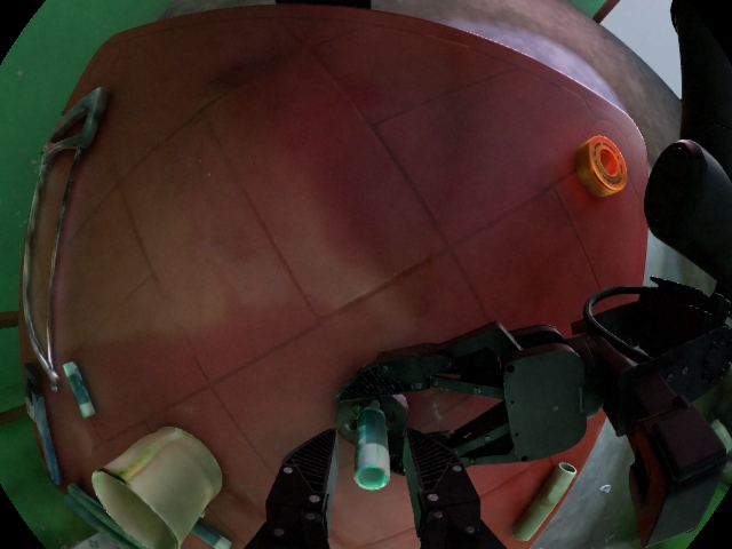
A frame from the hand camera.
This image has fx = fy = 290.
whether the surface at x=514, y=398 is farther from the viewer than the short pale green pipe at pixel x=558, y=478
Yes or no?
No

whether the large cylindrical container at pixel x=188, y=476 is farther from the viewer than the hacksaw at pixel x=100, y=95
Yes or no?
No

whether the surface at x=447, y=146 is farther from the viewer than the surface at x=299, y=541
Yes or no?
Yes

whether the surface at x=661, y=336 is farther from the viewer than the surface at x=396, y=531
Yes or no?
No

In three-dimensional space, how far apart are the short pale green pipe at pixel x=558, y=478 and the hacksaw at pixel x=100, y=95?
70.7 cm

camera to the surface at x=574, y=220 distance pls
22.2 cm

